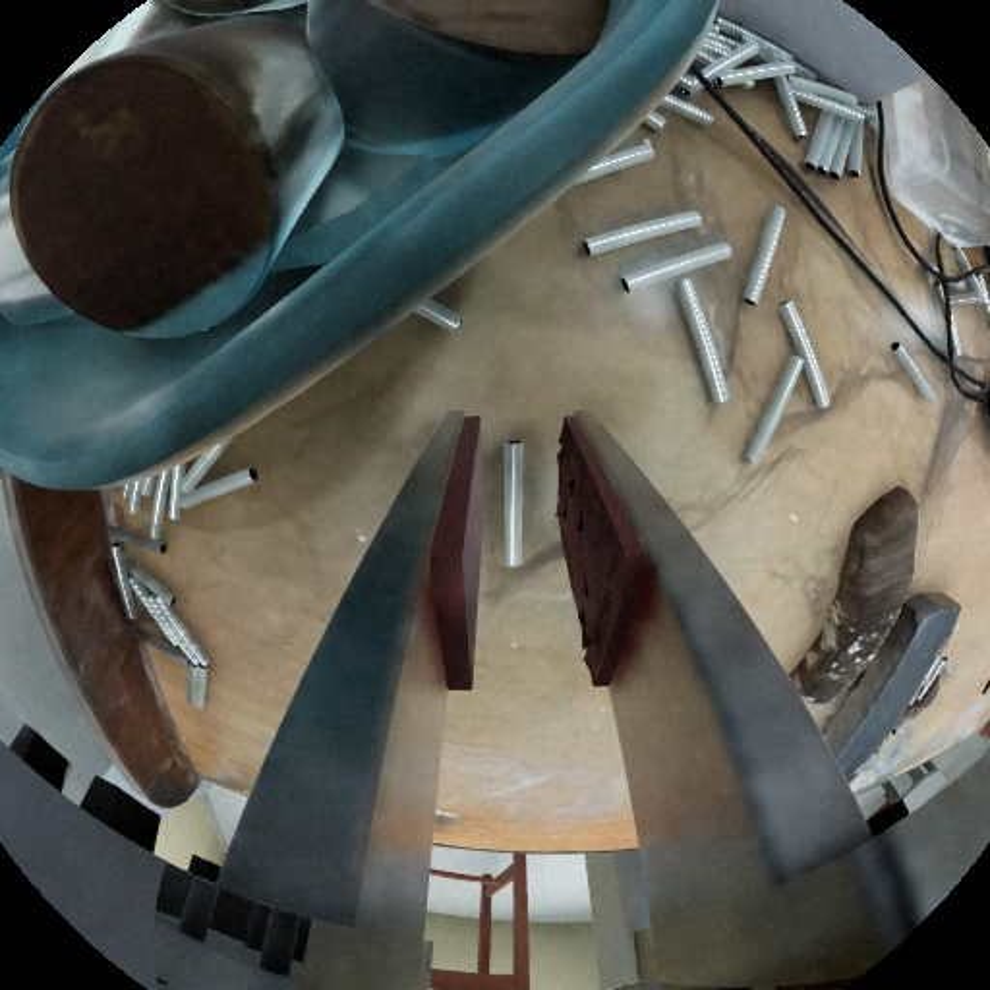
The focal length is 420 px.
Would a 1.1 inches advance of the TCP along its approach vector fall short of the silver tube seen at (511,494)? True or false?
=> false
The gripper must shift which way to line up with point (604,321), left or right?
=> right
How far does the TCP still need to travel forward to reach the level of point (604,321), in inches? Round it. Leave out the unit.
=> 1
